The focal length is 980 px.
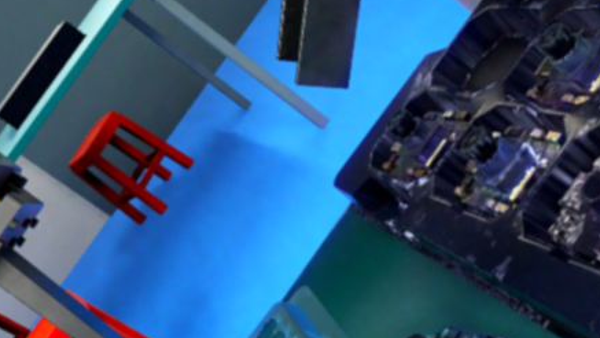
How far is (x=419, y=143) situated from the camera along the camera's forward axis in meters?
0.483

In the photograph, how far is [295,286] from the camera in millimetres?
549

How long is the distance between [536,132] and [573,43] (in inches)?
1.54

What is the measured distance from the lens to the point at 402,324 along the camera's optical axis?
0.430m

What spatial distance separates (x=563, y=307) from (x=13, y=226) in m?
0.175

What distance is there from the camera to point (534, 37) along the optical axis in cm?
44.8

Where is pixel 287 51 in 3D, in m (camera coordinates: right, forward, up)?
(-0.006, 0.485, 0.058)

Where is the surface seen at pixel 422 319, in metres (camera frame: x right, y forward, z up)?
(0.051, 0.420, -0.063)

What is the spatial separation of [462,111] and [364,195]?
0.220ft

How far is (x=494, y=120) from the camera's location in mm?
440

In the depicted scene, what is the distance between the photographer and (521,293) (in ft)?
1.114

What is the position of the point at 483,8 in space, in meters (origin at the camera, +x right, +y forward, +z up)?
(0.095, 0.516, 0.083)

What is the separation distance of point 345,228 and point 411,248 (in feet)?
0.265

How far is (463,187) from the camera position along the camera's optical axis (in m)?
0.436

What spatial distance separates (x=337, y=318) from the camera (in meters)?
0.485

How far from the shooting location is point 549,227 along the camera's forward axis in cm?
36.9
